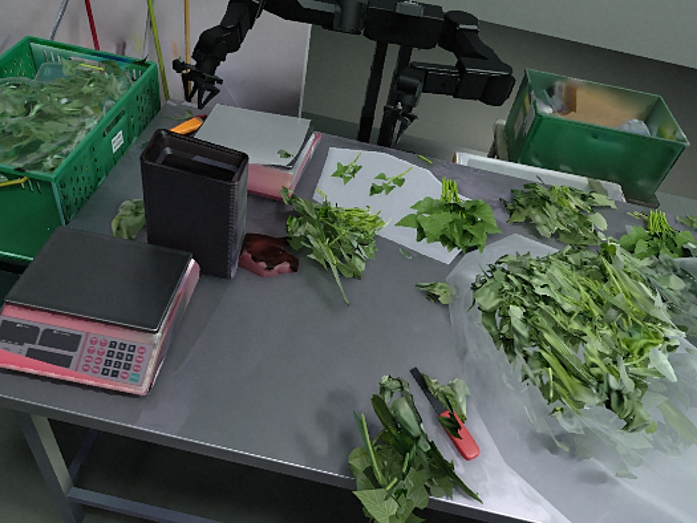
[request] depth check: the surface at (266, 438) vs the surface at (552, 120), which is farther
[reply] The surface at (552, 120).
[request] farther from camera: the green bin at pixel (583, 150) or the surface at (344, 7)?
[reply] The green bin at pixel (583, 150).
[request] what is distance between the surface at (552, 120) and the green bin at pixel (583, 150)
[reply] 20 centimeters.
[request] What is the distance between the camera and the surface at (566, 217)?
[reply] 163 centimeters.
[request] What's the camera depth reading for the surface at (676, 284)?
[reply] 148 centimeters.
